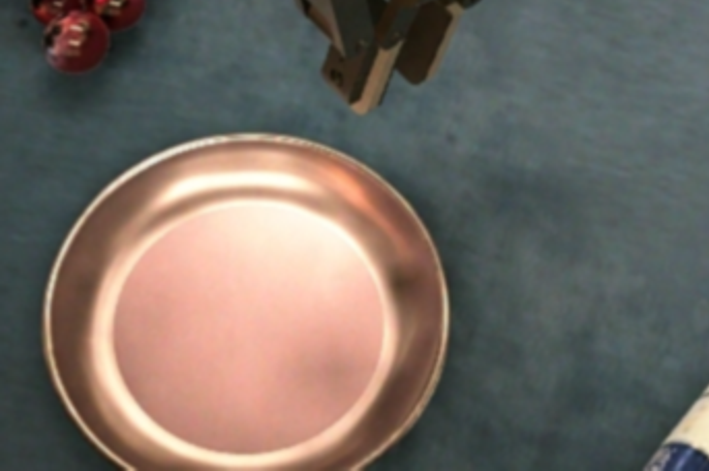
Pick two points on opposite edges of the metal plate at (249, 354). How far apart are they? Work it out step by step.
Physical size ≈ 13.9 cm
Edge pixels: (43, 301), (450, 301)
Size in pixels = 450 − 43 = 407 px
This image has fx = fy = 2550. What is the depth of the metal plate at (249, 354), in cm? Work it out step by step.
Depth = focal length × physical size ÷ size in pixels = 2550 × 13.9 ÷ 407 = 87.1 cm
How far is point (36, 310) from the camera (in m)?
0.885
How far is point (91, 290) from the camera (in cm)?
88.5
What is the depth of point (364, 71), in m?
0.832
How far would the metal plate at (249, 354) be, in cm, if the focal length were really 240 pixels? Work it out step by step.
Depth = focal length × physical size ÷ size in pixels = 240 × 13.9 ÷ 407 = 8.2 cm
